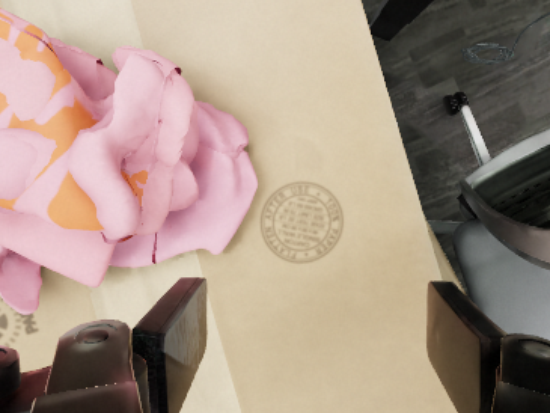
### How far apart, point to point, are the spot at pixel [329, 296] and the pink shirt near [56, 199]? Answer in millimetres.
167 millimetres

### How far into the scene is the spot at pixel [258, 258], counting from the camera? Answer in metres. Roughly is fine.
0.28 metres

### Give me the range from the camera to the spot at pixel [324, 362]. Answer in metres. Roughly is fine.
0.29 metres

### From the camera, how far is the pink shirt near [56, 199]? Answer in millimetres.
198 millimetres

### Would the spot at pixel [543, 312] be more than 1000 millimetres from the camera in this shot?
no

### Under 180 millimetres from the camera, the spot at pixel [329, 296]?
no

